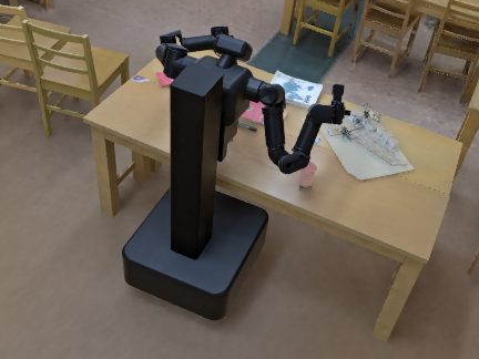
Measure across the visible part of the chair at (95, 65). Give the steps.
Physical span ≈ 58.0 cm
Opposite edges: (36, 78), (128, 59)
Span in the image = √((128 − 36)² + (78 − 59)²) = 94 px
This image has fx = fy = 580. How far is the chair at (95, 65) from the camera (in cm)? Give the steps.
Depth = focal length × physical span ÷ span in the image = 580 × 58.0 ÷ 94 = 357.9 cm
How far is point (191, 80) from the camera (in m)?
2.235
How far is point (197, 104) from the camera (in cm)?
220.4
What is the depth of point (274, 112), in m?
2.436
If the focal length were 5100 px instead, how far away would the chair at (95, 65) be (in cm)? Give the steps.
Depth = focal length × physical span ÷ span in the image = 5100 × 58.0 ÷ 94 = 3146.8 cm
